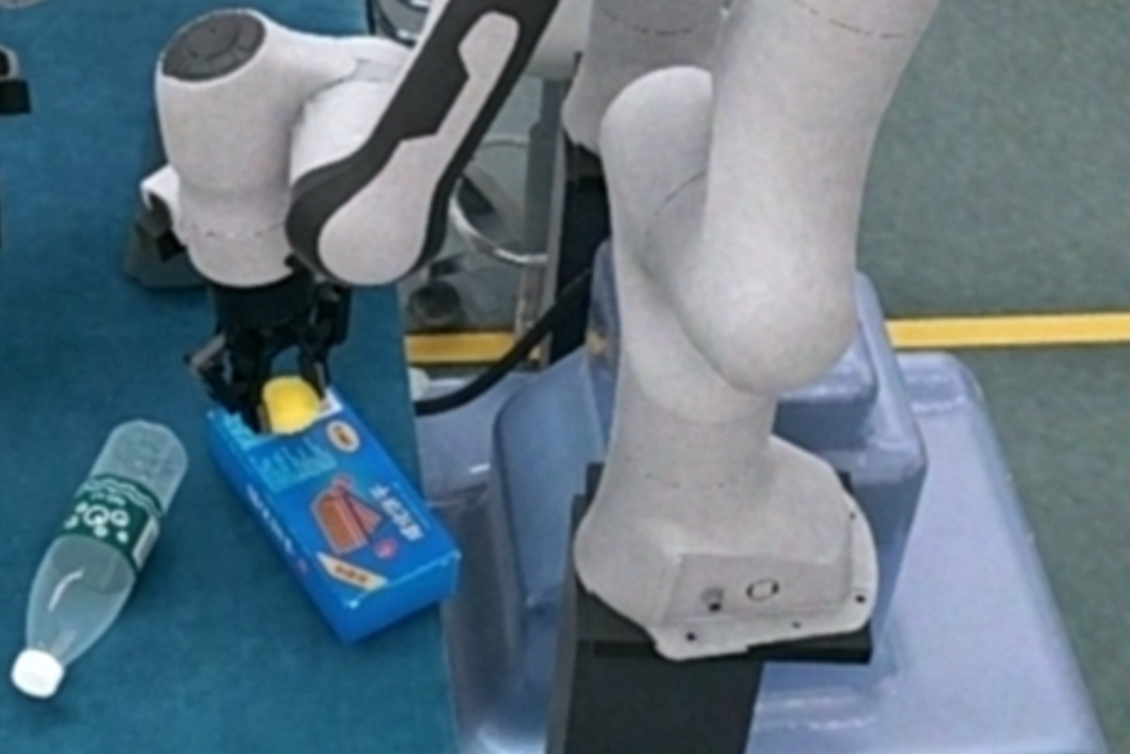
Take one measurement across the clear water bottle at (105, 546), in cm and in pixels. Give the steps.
Real size: about 6.2 cm
Endpoints: (61, 525), (140, 564)
Size in the image = sqrt((140 - 61)^2 + (564 - 525)^2) = 88 px
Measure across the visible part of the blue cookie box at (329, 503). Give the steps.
Real size: about 10.6 cm
Endpoints: (274, 542), (392, 460)
Size in the image = sqrt((392 - 274)^2 + (542 - 460)^2) = 144 px
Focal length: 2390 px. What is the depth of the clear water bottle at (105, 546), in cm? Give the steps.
Depth = focal length * real size / size in the image = 2390 * 6.2 / 88 = 168.4 cm
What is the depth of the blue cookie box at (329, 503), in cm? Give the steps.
Depth = focal length * real size / size in the image = 2390 * 10.6 / 144 = 175.9 cm
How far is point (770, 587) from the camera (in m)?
1.717
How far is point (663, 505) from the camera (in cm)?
165.8
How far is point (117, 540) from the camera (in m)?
1.695
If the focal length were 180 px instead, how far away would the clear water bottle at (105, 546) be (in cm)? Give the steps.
Depth = focal length * real size / size in the image = 180 * 6.2 / 88 = 12.7 cm
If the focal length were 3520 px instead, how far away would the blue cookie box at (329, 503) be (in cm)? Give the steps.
Depth = focal length * real size / size in the image = 3520 * 10.6 / 144 = 259.1 cm
